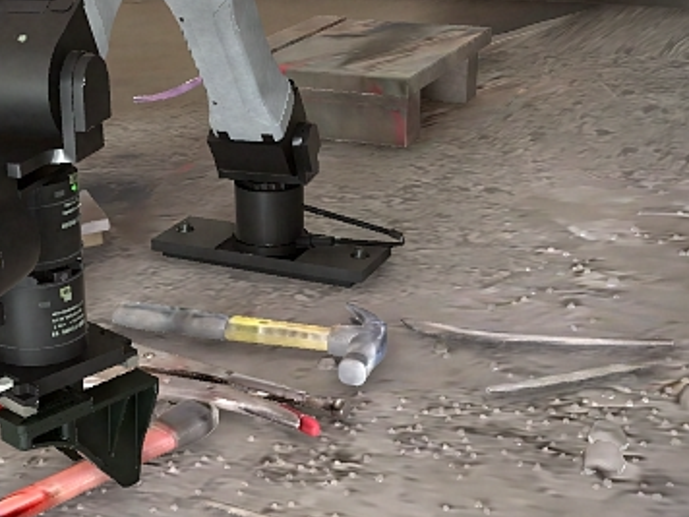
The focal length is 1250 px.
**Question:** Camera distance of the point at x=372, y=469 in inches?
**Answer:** 31.4 in

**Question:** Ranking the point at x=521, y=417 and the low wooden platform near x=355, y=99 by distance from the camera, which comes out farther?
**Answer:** The low wooden platform near x=355, y=99

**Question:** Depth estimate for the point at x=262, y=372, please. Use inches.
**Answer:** 36.4 in

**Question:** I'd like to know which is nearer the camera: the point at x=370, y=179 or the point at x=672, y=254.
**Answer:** The point at x=672, y=254

